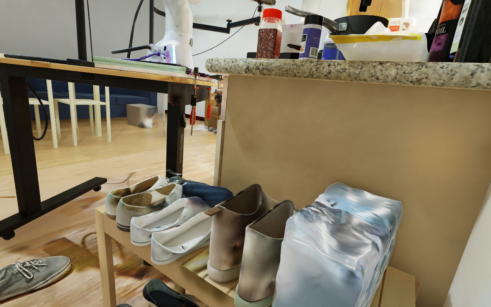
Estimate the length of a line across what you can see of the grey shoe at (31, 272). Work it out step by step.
True span: about 10.8 cm
Endpoints: (27, 260), (37, 288)
Span in pixels = sqrt((37 - 27)^2 + (288 - 260)^2) = 30 px
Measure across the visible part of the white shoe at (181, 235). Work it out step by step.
True span: about 5.9 cm
Endpoints: (177, 226), (188, 253)
Span in pixels = sqrt((188 - 177)^2 + (253 - 226)^2) = 29 px
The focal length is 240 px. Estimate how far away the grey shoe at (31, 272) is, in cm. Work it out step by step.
Depth = focal length * true span / span in pixels = 240 * 10.8 / 30 = 86.4 cm
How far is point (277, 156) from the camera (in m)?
0.622
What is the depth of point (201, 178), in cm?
209.1
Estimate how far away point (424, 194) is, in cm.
46.2
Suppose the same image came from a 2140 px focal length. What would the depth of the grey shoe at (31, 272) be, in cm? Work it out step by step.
Depth = focal length * true span / span in pixels = 2140 * 10.8 / 30 = 770.4 cm
